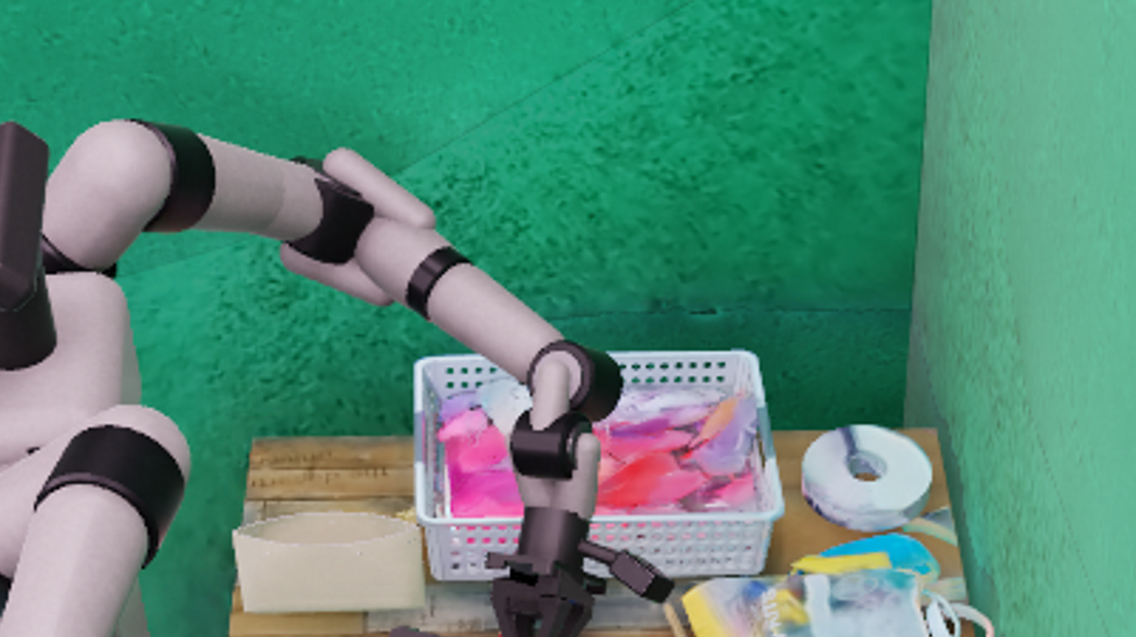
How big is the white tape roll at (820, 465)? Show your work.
Actual size ≈ 12.5 cm
Endpoints: (801, 478), (931, 478)
Apparent size = 931 − 801 = 130 px
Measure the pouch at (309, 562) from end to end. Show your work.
Actual size ≈ 16.6 cm
Endpoints: (238, 564), (421, 559)
Apparent size = √((421 − 238)² + (564 − 559)²) = 183 px
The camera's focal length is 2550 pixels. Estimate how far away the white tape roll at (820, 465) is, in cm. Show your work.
Distance from the camera = focal length × actual size / apparent size = 2550 × 12.5 / 130 = 245.2 cm
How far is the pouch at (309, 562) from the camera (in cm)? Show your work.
Distance from the camera = focal length × actual size / apparent size = 2550 × 16.6 / 183 = 231.3 cm
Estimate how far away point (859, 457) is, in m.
2.481
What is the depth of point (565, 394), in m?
2.079
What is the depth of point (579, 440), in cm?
207.3
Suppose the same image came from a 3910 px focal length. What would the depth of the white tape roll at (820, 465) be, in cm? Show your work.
Distance from the camera = focal length × actual size / apparent size = 3910 × 12.5 / 130 = 376.0 cm
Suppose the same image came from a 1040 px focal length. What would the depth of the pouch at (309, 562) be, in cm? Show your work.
Distance from the camera = focal length × actual size / apparent size = 1040 × 16.6 / 183 = 94.3 cm
